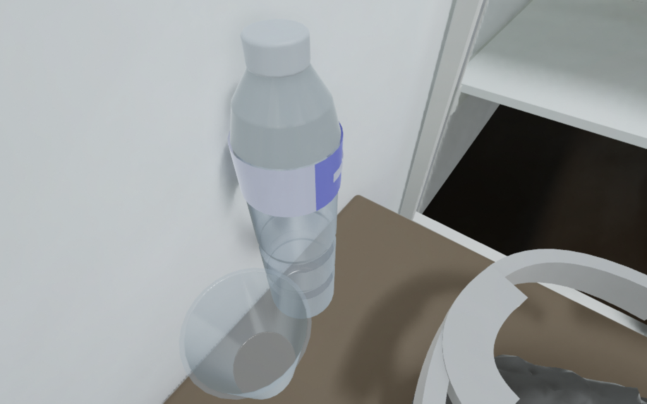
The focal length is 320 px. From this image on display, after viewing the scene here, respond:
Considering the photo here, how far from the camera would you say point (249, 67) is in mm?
147

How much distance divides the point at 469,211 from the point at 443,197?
92mm

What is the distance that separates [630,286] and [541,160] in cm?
118.7

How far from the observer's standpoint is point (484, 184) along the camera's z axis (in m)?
1.13

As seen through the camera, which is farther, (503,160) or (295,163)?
(503,160)

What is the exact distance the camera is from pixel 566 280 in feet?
0.81

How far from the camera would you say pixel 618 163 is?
1.20 meters

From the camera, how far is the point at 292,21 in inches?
5.96

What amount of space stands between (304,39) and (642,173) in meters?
1.56

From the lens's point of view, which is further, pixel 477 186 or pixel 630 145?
pixel 630 145

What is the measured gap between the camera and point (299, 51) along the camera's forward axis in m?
0.14

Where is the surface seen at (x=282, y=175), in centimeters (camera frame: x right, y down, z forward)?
(-2.2, -1.4, 16.4)

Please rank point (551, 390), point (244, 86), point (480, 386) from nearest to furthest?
point (244, 86), point (480, 386), point (551, 390)

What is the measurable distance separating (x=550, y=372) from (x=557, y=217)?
3.240 ft

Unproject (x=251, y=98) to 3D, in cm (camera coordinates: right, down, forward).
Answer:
(-3.4, -4.9, 15.0)

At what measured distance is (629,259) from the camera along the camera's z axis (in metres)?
0.91

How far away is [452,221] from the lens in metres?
1.01
